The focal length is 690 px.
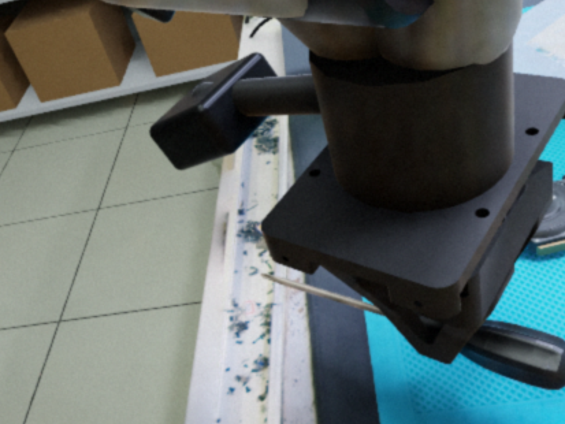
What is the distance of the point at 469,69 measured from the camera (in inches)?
7.03

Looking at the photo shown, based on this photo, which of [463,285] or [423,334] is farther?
[423,334]

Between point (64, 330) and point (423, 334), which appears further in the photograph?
point (64, 330)

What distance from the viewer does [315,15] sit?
0.478ft

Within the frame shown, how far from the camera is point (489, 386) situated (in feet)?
0.991

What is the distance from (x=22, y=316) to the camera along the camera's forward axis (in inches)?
61.77

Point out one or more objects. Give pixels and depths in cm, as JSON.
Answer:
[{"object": "dark handled screwdriver", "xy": [534, 364], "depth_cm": 25.7}]

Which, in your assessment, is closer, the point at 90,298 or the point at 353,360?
the point at 353,360

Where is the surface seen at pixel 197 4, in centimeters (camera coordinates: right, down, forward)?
(-1.5, -3.6, 12.0)

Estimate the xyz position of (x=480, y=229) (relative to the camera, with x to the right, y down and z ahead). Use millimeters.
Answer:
(55, 5, 198)

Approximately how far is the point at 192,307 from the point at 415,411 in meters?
1.199

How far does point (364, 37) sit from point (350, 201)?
54mm

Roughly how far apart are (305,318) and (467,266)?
0.179 m

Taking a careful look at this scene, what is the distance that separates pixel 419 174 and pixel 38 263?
1649mm

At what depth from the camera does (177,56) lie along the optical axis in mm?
2053

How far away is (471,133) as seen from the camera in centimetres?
19.2

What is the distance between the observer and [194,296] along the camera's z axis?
4.889 ft

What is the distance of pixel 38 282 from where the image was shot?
64.89 inches
